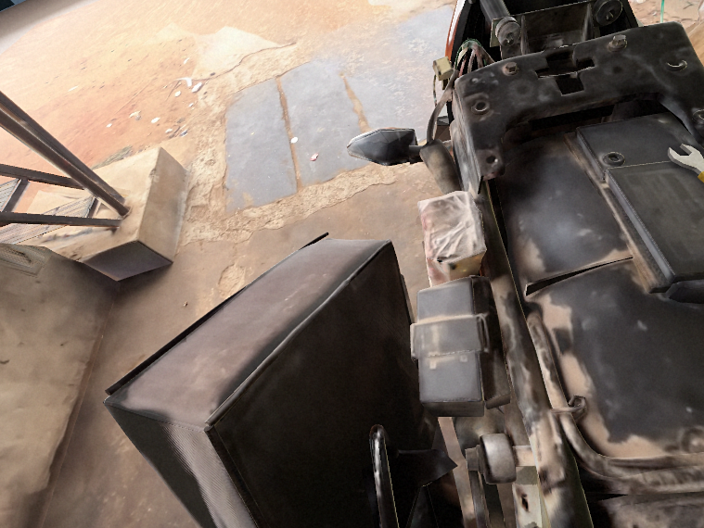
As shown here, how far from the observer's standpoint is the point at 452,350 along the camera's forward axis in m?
0.255

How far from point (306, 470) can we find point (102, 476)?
1295mm

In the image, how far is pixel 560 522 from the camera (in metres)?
0.202

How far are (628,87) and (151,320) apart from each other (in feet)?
5.358

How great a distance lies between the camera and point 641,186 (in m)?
0.239

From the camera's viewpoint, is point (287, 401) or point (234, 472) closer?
point (234, 472)

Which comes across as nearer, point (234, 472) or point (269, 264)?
point (234, 472)

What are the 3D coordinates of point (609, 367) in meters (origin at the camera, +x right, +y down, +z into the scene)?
(0.180, 0.072, 0.221)

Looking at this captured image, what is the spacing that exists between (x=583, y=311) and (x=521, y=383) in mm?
70

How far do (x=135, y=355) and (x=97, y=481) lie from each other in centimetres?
41.2

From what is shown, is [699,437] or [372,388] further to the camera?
[372,388]

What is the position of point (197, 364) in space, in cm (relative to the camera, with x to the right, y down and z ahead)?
(-11.1, 7.4, 26.2)

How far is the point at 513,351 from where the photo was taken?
0.251 metres

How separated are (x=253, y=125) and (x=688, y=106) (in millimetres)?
2117

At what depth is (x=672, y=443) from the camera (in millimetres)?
199

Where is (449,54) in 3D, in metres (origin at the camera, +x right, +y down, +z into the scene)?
(0.110, -0.231, 0.365)

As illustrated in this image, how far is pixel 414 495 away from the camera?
30.5 centimetres

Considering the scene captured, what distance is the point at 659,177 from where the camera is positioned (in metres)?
0.241

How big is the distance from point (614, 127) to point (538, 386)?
0.786ft

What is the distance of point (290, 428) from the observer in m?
0.255

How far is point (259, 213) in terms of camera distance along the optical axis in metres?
1.617

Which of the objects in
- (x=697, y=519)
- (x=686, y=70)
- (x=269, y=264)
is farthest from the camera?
(x=269, y=264)

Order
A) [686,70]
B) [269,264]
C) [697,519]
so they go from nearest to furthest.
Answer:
[697,519], [686,70], [269,264]
